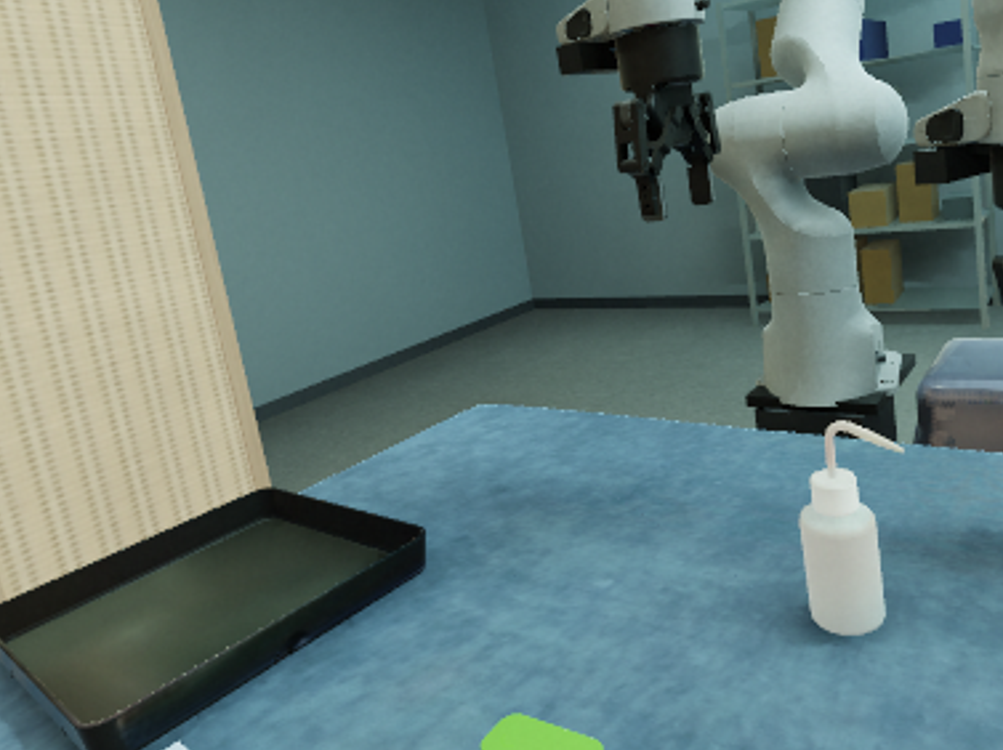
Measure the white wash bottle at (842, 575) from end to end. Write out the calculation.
Actual size ~ 8.5 cm
Edges: (837, 518), (849, 635)
Size in the image = sqrt((849 - 837)**2 + (635 - 518)**2) = 118 px
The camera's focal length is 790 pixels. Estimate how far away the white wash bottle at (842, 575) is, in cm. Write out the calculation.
Depth = focal length * actual size / size in the image = 790 * 8.5 / 118 = 56.9 cm
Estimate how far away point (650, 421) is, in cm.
102.9
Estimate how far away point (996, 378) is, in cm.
92.3
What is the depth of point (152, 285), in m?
1.360
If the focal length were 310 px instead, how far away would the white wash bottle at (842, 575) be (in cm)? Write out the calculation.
Depth = focal length * actual size / size in the image = 310 * 8.5 / 118 = 22.3 cm
